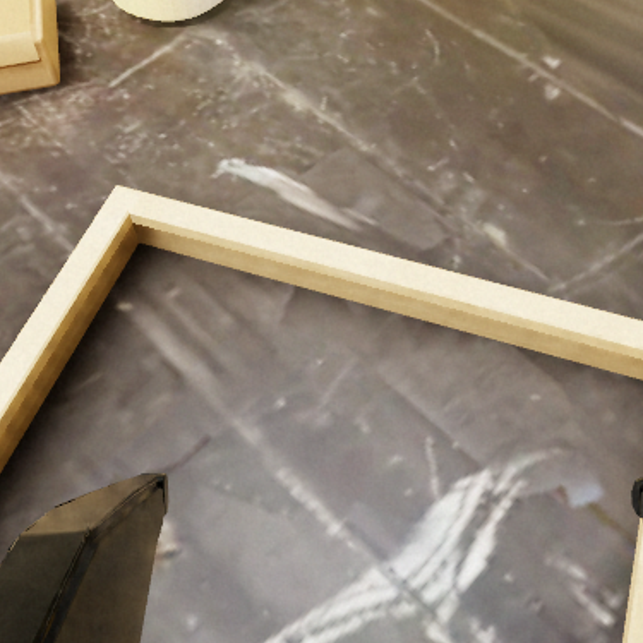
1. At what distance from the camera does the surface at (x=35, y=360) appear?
10.4 inches
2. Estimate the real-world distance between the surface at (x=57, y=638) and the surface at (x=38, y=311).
8.6 inches
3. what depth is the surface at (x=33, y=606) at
2.7 inches
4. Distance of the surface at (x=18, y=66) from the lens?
13.9 inches
